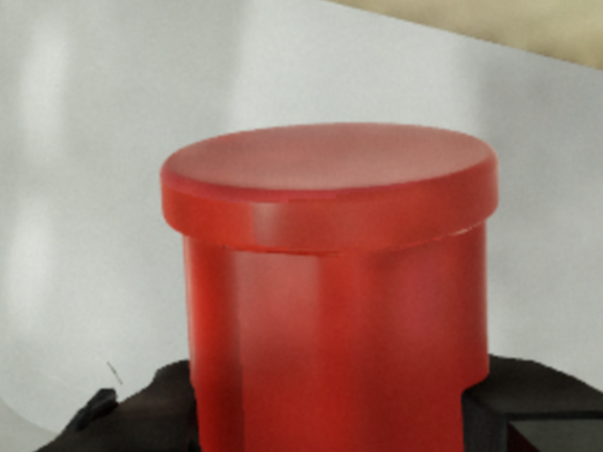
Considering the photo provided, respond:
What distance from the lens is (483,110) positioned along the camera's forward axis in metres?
0.17

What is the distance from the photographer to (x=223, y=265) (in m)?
0.12

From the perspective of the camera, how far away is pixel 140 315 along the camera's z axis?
19.4 cm

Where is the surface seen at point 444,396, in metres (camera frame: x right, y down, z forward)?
(0.012, 0.015, 0.126)

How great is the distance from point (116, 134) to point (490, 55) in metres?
0.05

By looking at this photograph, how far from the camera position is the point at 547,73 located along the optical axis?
16.5cm

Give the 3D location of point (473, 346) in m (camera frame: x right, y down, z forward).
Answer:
(0.015, 0.010, 0.128)

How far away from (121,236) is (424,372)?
0.244 feet

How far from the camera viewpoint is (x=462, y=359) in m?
0.13

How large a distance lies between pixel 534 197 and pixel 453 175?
5.2 cm

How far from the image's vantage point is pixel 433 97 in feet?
0.56

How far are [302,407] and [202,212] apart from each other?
1.8cm

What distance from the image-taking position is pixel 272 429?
0.409 feet

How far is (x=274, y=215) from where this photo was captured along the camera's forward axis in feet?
0.39

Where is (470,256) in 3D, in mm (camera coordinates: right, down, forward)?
(14, 3, 126)

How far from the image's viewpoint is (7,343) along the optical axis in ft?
0.66
